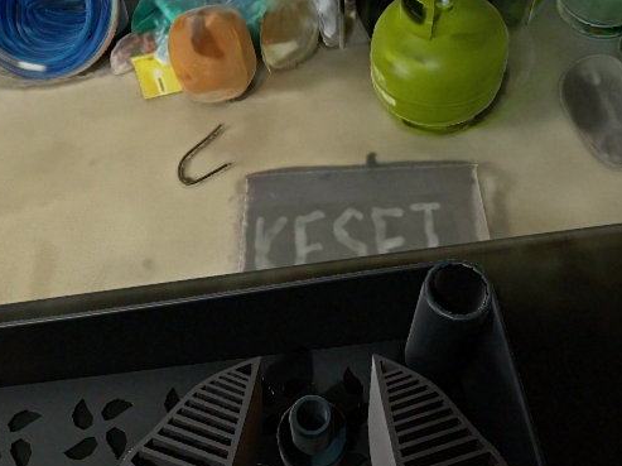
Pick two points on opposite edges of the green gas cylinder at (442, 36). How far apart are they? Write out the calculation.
Physical size ≈ 24.8 cm
Endpoints: (380, 16), (507, 58)
Size in pixels = √((507 − 380)² + (58 − 16)²) = 134 px
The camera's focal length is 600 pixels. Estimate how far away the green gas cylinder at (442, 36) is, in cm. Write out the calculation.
Distance from the camera = focal length × physical size / size in pixels = 600 × 24.8 / 134 = 111.0 cm
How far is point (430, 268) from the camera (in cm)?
16.3
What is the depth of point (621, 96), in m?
1.17
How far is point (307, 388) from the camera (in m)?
0.19
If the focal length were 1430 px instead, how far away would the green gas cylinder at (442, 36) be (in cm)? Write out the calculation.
Distance from the camera = focal length × physical size / size in pixels = 1430 × 24.8 / 134 = 264.7 cm
